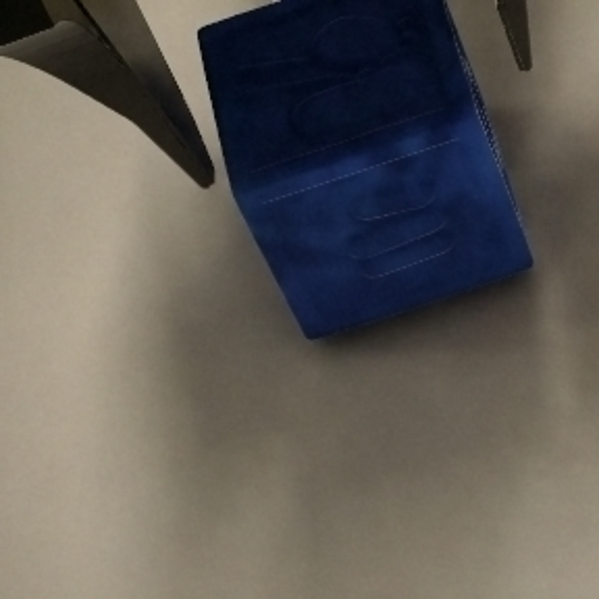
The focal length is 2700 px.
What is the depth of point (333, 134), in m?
0.570
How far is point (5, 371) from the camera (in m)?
0.622
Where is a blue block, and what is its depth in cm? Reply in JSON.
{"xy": [346, 167], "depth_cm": 56.5}
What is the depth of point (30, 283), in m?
0.637
